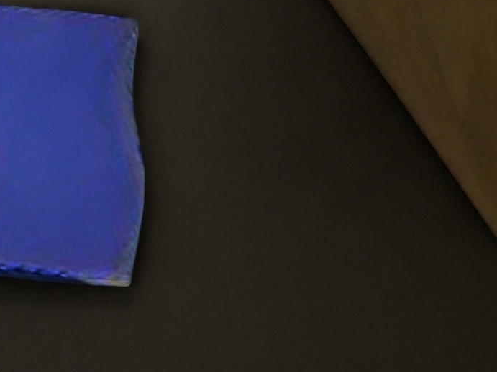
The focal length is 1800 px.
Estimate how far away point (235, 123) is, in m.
0.761
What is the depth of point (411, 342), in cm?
72.9
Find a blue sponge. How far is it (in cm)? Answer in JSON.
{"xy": [42, 120], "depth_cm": 74.1}
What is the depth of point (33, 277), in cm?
73.1
